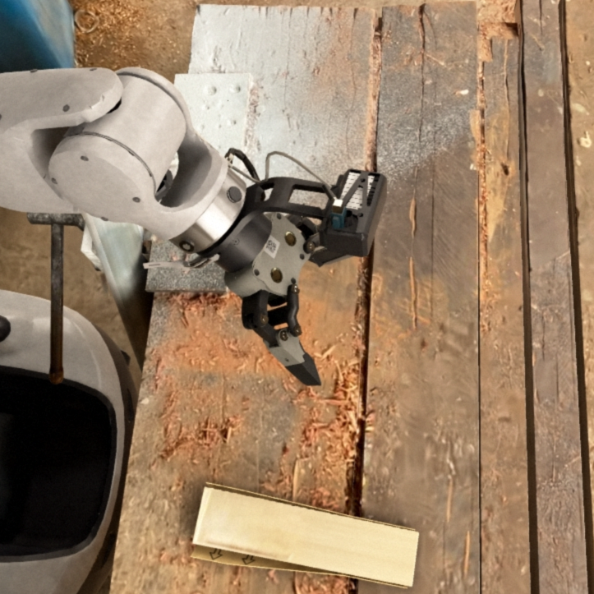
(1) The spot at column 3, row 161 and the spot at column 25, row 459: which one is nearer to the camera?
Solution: Weighing the spot at column 3, row 161 against the spot at column 25, row 459 for camera distance, the nearer is the spot at column 3, row 161.
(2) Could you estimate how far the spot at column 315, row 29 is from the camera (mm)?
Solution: The spot at column 315, row 29 lies at roughly 946 mm from the camera.
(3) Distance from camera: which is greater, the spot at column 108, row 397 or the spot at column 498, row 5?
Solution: Comparing how far the spot at column 108, row 397 and the spot at column 498, row 5 are from the camera, the farther is the spot at column 498, row 5.
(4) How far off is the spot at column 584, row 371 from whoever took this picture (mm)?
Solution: Looking through the camera, the spot at column 584, row 371 is about 791 mm away.
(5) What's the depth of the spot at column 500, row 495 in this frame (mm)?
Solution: Judging by eye, the spot at column 500, row 495 is 768 mm from the camera.
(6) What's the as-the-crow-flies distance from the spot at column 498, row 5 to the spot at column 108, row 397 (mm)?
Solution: A straight line from the spot at column 498, row 5 to the spot at column 108, row 397 would be 1308 mm long.
